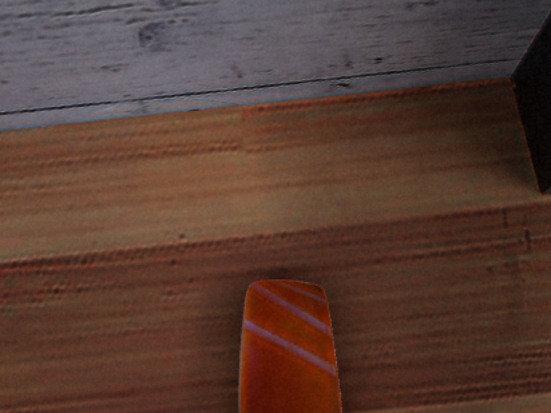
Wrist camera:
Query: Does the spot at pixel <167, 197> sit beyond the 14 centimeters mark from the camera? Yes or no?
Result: yes
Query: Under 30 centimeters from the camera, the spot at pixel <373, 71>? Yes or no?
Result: yes
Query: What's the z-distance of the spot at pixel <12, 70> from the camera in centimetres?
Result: 19.7
